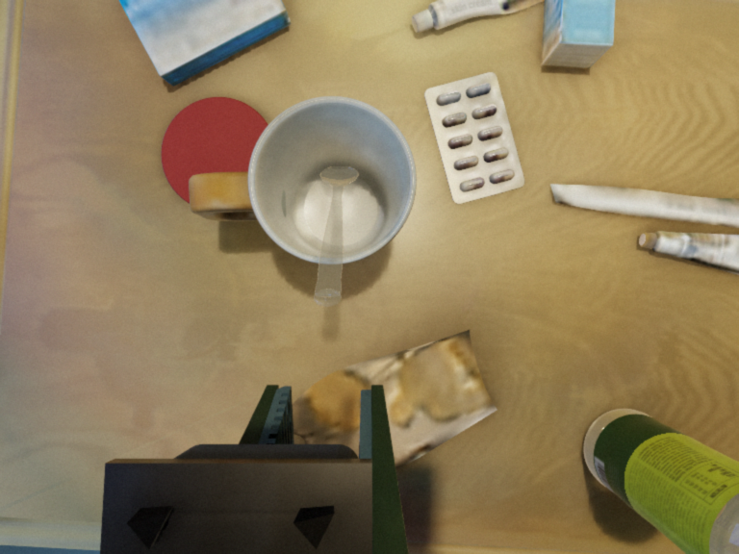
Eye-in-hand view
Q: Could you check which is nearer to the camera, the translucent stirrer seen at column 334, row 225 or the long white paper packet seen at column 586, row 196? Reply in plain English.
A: The translucent stirrer is in front.
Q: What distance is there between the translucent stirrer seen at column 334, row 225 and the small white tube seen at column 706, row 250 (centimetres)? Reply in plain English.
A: It comes to 29.3 cm.
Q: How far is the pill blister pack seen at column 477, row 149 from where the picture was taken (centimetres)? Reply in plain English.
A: The camera is 40.2 cm from the pill blister pack seen at column 477, row 149.
